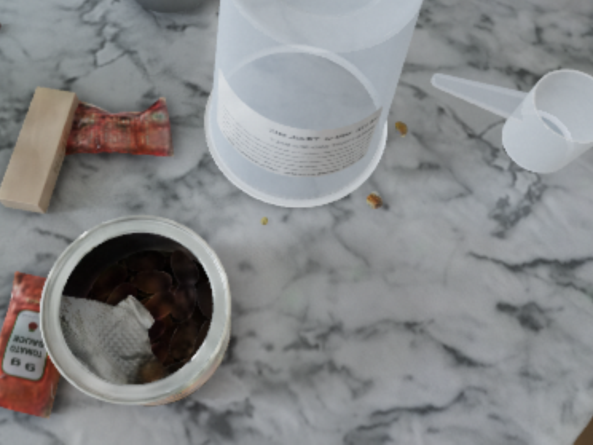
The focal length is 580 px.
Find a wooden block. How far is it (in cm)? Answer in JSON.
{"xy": [47, 145], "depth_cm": 34.2}
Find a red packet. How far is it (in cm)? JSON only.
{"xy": [136, 133], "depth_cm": 35.3}
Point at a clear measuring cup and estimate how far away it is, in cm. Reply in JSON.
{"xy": [568, 102], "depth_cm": 35.6}
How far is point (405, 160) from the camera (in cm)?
36.1
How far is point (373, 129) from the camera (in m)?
0.301
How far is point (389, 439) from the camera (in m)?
0.301
